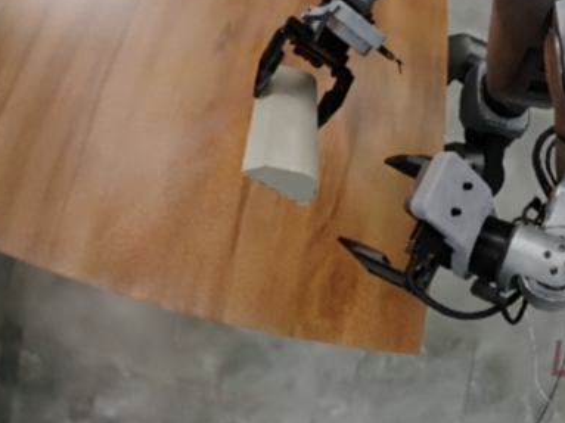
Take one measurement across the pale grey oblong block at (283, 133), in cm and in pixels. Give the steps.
True span: about 6.3 cm
Endpoints: (249, 127), (316, 140)
Span in the image = sqrt((316 - 249)^2 + (140 - 127)^2) = 68 px
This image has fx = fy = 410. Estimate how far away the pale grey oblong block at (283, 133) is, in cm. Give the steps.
Depth = focal length * true span / span in the image = 410 * 6.3 / 68 = 38.0 cm
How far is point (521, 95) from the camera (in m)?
0.471
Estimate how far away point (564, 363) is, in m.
1.218
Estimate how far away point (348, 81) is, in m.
0.438
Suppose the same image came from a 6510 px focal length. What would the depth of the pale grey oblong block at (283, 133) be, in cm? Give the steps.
Depth = focal length * true span / span in the image = 6510 * 6.3 / 68 = 603.1 cm
